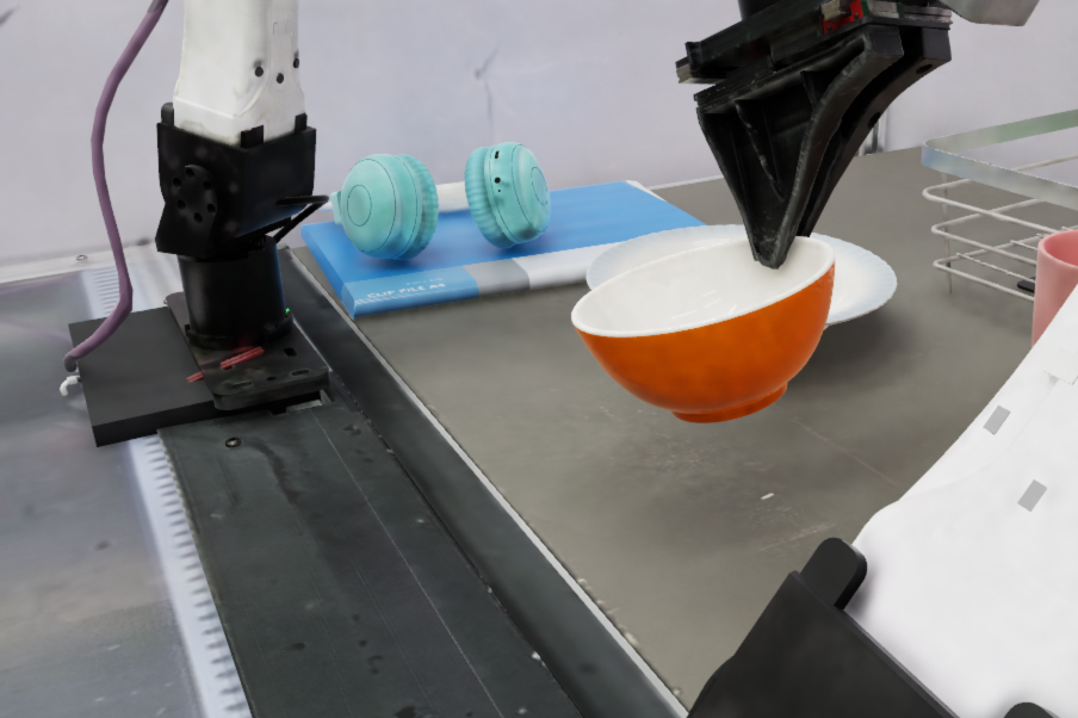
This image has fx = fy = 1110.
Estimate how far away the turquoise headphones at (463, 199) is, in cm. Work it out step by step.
Actual size ≈ 17.3 cm
Edges: (332, 212), (549, 192)
Size in the image = √((549 − 332)² + (212 − 192)²) = 218 px
Distance from the camera = focal length × actual size ÷ size in the image = 1110 × 17.3 ÷ 218 = 88.1 cm
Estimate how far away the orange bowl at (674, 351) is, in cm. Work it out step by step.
Actual size ≈ 10.0 cm
Edges: (598, 362), (830, 304)
Size in the image = √((830 − 598)² + (362 − 304)²) = 239 px
Distance from the camera = focal length × actual size ÷ size in the image = 1110 × 10.0 ÷ 239 = 46.4 cm
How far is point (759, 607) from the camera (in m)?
0.495
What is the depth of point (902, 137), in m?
1.289
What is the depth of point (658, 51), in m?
1.160
